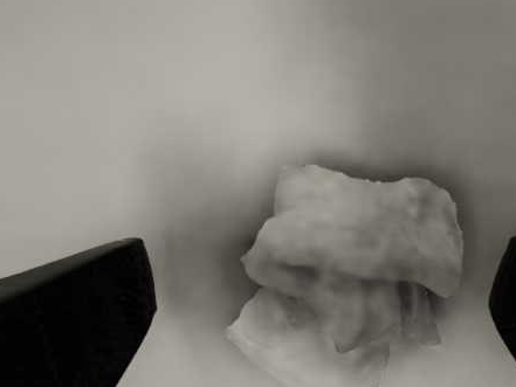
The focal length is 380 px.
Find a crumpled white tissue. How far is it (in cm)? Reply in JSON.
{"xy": [328, 260], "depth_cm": 9.3}
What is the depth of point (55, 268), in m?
0.066
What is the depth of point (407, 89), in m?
0.092
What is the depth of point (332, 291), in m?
0.093
